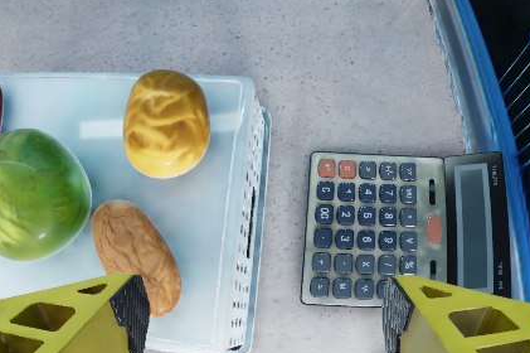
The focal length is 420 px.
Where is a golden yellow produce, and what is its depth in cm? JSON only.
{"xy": [160, 114], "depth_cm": 27.7}
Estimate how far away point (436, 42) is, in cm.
47.0
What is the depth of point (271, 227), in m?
0.386
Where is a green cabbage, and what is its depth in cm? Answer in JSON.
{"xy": [22, 207], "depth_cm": 23.3}
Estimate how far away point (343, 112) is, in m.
0.433
